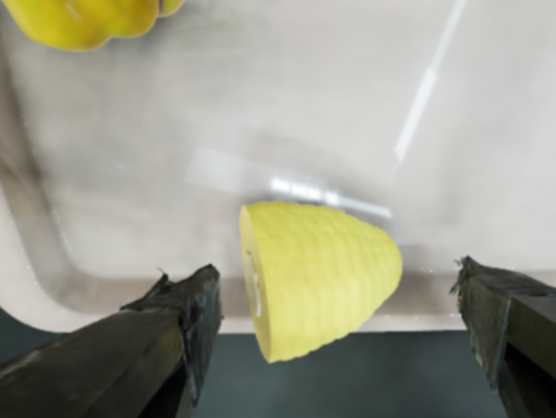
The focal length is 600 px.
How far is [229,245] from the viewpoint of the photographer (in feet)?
0.53

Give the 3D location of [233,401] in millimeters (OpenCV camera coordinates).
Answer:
(-14, 61, 193)

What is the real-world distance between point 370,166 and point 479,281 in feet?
0.14

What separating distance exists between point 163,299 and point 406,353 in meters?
0.09

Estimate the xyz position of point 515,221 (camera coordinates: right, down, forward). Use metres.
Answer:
(0.063, 0.003, 0.158)

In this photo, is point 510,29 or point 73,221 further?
point 73,221

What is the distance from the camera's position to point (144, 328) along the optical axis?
10.6 centimetres

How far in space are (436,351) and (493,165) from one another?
0.06m

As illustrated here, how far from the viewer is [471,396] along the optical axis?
19.2cm

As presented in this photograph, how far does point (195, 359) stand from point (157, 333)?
1.00 inches

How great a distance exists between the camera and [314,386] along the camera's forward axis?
0.19 m

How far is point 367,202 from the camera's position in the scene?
15.6 cm

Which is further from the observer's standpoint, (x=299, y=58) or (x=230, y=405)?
(x=230, y=405)

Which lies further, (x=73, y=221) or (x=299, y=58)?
(x=73, y=221)

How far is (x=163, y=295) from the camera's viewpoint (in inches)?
4.79

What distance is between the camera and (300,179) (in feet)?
0.50

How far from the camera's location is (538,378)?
0.12 meters

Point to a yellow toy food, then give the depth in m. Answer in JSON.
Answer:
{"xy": [307, 259], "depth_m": 0.130}
